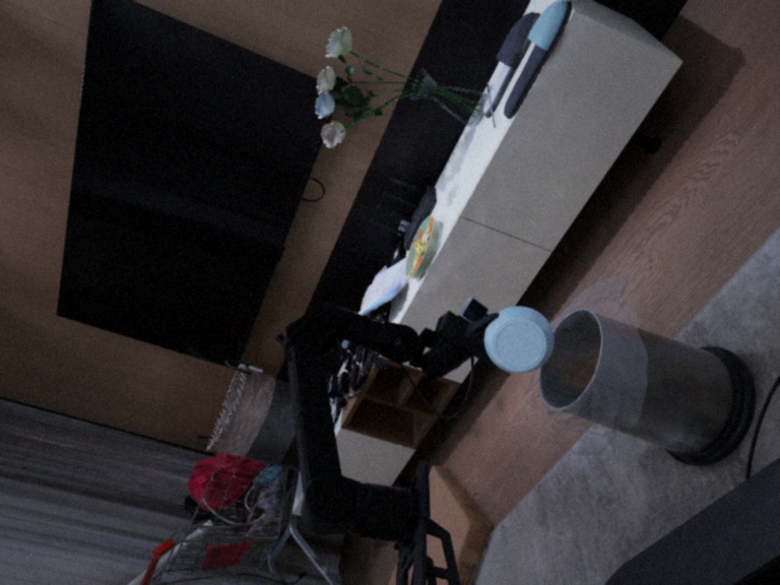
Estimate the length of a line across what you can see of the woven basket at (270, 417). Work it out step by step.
Physical size ≈ 32.0 cm
Edge pixels: (247, 457), (265, 374)
Apparent size = sqrt((265 - 247)^2 + (457 - 374)^2) = 85 px
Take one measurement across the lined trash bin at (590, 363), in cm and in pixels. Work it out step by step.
Physical size ≈ 24.9 cm
Edge pixels: (573, 300), (609, 433)
Apparent size = sqrt((609 - 573)^2 + (433 - 300)^2) = 138 px
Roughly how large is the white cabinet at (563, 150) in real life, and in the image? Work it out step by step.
Physical size ≈ 55.6 cm
Edge pixels: (515, 236), (628, 34)
Apparent size = sqrt((628 - 515)^2 + (236 - 34)^2) = 231 px
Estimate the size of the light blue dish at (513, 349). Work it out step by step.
Physical size ≈ 11.5 cm
Edge pixels: (498, 367), (541, 313)
Apparent size = sqrt((541 - 498)^2 + (367 - 313)^2) = 69 px
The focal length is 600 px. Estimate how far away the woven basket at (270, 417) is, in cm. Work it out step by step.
Distance from the camera = focal length * physical size / apparent size = 600 * 32.0 / 85 = 225.9 cm
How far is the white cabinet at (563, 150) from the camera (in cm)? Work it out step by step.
Distance from the camera = focal length * physical size / apparent size = 600 * 55.6 / 231 = 144.4 cm
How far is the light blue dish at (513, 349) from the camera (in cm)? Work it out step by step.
Distance from the camera = focal length * physical size / apparent size = 600 * 11.5 / 69 = 100.0 cm
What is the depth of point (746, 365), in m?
1.068
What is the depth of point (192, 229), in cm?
207.2
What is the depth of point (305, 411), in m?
0.990
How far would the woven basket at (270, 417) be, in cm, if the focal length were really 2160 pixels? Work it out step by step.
Distance from the camera = focal length * physical size / apparent size = 2160 * 32.0 / 85 = 813.2 cm
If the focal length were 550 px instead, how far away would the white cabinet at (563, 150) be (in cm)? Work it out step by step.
Distance from the camera = focal length * physical size / apparent size = 550 * 55.6 / 231 = 132.4 cm
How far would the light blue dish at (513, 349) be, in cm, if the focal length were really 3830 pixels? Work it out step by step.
Distance from the camera = focal length * physical size / apparent size = 3830 * 11.5 / 69 = 638.3 cm
